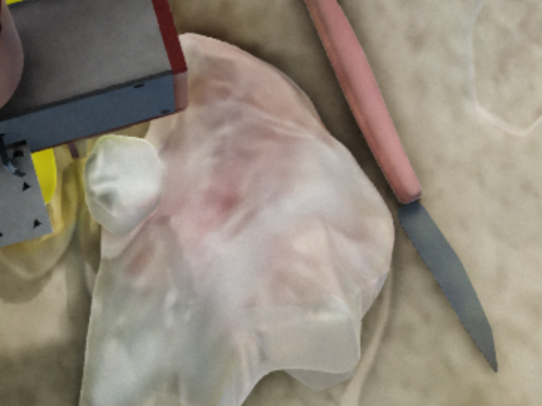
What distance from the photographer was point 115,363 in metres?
0.91

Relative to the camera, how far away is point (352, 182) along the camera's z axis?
931mm

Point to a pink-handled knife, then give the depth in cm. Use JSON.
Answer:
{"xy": [437, 262], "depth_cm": 94.7}

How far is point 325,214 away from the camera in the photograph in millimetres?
909

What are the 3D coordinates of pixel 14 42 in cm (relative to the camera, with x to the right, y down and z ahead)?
(-8.8, -5.5, 71.1)

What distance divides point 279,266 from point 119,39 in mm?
160

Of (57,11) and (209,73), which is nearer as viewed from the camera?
(57,11)

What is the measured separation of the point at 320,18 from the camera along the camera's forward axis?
0.95m

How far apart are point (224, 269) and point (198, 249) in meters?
0.02

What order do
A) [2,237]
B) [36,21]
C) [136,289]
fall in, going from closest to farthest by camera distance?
[36,21]
[2,237]
[136,289]

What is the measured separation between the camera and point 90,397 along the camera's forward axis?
36.20 inches

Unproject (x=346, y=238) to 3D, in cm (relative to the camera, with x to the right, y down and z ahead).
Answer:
(3.3, 1.6, 91.4)

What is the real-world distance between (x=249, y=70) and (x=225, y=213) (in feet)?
0.24

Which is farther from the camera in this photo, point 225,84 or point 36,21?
point 225,84

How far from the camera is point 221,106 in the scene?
0.92 metres

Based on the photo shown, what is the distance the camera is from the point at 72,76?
0.77 metres

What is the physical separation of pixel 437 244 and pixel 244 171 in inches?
4.02

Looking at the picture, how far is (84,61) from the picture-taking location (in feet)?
2.52
